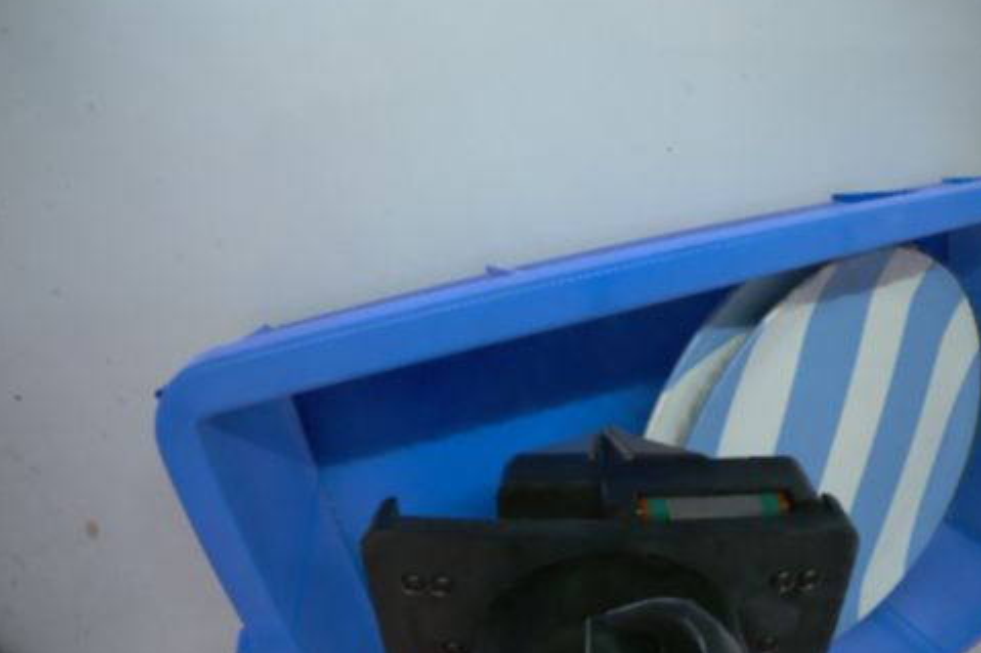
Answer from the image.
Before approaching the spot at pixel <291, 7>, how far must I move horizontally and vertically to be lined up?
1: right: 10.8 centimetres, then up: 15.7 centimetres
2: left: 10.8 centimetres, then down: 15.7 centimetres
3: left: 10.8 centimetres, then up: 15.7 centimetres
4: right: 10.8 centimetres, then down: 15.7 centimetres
3: left: 10.8 centimetres, then up: 15.7 centimetres
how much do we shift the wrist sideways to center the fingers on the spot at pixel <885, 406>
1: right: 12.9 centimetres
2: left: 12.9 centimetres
1: right: 12.9 centimetres
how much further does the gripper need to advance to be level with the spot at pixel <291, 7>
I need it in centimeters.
1.2 centimetres.
